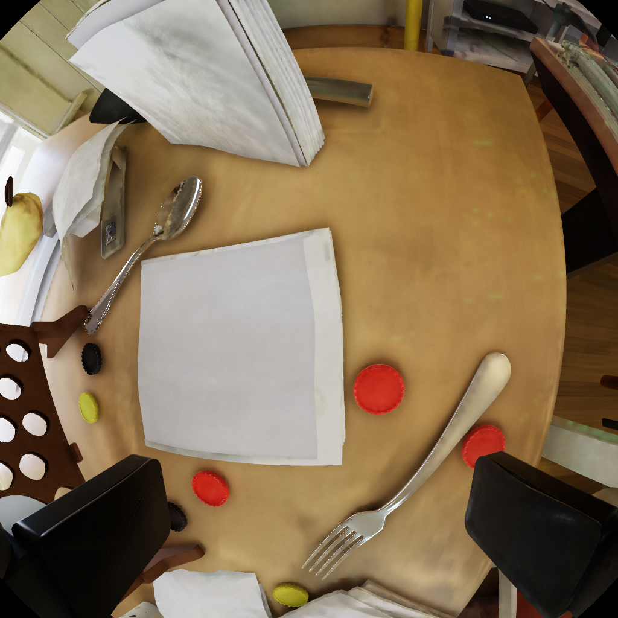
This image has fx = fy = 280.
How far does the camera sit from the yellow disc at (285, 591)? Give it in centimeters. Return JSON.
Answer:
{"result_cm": 15.6}
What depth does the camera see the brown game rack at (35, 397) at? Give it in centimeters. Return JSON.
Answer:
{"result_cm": 15.6}
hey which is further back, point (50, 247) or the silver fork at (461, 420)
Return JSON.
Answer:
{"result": "point (50, 247)"}
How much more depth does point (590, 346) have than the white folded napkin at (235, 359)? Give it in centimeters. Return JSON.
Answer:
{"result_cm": 52.6}
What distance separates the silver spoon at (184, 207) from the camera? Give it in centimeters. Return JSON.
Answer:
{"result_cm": 21.0}
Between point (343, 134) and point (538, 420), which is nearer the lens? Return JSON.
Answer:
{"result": "point (538, 420)"}
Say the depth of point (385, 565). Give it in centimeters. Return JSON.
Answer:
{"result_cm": 15.0}
